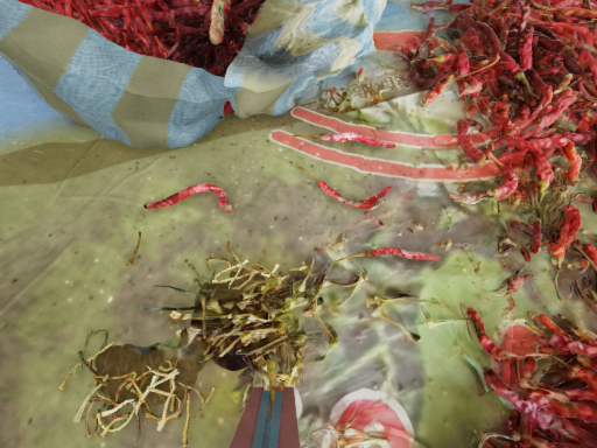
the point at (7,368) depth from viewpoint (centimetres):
26
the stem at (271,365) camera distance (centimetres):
12
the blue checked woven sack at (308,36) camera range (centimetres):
36
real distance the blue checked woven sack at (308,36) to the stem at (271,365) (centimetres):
37
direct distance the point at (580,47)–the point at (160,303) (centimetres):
55
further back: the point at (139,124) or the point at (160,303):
point at (139,124)
